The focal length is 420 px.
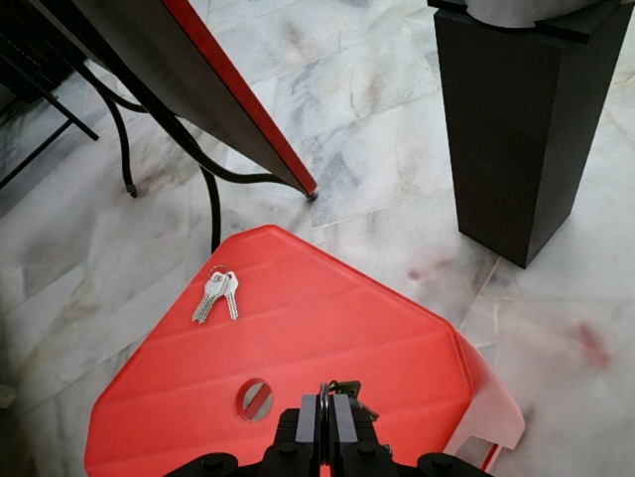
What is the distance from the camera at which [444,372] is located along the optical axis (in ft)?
1.010

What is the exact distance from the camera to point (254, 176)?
2.822 feet

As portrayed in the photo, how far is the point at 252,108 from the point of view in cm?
51.5

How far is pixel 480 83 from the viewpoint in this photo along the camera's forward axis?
47.7 cm

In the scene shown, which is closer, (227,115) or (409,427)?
(409,427)

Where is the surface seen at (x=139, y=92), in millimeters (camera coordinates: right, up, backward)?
(-258, 210, -611)

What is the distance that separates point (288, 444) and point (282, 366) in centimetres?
24.8

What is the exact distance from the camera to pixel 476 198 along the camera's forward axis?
0.683 metres

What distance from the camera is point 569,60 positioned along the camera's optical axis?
0.394 m

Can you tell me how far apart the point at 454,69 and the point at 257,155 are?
33.7cm

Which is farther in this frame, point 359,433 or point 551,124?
point 551,124

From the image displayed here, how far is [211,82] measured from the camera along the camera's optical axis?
510 millimetres

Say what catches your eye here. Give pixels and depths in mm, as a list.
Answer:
- folded table (173,79): 648 mm
- black folding chair (77,122): 1402 mm

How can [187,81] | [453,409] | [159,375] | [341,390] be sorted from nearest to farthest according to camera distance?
[341,390] → [453,409] → [159,375] → [187,81]

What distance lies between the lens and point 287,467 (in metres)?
0.103

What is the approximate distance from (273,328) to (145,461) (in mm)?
151

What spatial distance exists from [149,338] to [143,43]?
0.407m

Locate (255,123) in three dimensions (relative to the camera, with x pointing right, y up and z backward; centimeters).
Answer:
(-7.9, 14.6, -53.9)
